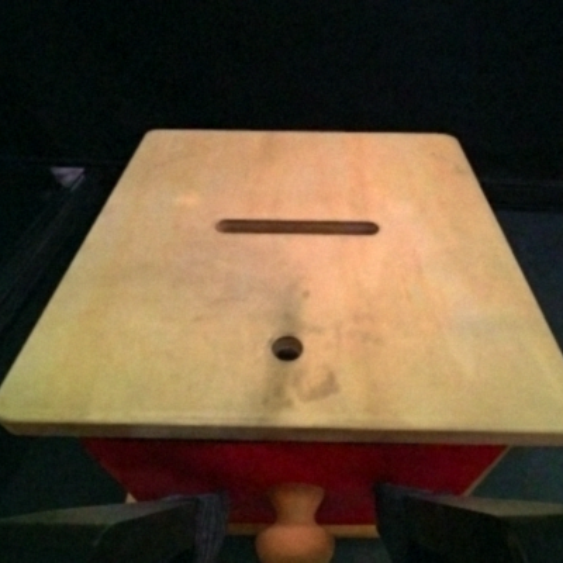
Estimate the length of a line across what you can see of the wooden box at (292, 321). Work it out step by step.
Real size ≈ 15.2 cm
Endpoints: (58, 436), (496, 221)
Size in the image = √((496 − 58)² + (436 − 221)²) = 488 px
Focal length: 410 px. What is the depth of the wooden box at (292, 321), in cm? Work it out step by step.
Depth = focal length × real size / size in the image = 410 × 15.2 / 488 = 12.8 cm
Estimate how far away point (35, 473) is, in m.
0.19
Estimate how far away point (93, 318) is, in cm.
12.1
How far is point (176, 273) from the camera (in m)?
0.13
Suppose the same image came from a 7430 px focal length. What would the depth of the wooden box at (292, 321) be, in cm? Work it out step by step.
Depth = focal length × real size / size in the image = 7430 × 15.2 / 488 = 231.4 cm
